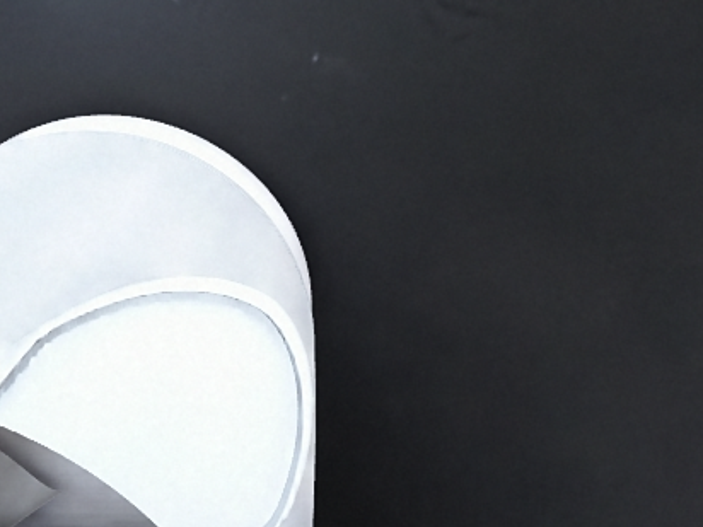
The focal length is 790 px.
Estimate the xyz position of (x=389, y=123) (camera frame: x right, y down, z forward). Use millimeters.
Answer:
(13, -47, 271)

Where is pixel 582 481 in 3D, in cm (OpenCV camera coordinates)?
(9.1, 8.6, 31.5)

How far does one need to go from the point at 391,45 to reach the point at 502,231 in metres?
0.075

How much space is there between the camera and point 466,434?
30.5 centimetres

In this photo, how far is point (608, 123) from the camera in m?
0.278

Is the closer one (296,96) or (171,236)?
(171,236)

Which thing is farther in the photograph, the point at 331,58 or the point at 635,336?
the point at 635,336

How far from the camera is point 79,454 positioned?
0.098 meters

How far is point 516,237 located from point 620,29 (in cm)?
7.5

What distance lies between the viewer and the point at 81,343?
97mm

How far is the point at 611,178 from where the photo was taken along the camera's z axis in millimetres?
283

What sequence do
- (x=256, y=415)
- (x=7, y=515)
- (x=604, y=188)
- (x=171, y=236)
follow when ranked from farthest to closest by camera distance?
(x=604, y=188) → (x=7, y=515) → (x=171, y=236) → (x=256, y=415)

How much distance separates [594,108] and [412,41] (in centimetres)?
6.6

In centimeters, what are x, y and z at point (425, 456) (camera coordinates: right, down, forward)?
(2.9, 7.4, 30.6)

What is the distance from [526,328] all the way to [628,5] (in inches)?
4.48

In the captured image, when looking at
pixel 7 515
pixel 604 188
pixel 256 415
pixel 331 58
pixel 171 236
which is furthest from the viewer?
pixel 604 188

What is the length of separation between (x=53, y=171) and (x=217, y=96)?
100 mm

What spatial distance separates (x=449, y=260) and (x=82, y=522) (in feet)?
0.502

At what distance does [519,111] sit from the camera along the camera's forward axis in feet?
0.899

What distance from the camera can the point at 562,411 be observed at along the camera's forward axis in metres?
0.306

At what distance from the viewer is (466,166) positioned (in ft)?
0.910

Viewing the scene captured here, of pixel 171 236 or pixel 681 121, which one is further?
pixel 681 121

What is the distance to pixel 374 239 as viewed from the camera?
0.281 metres
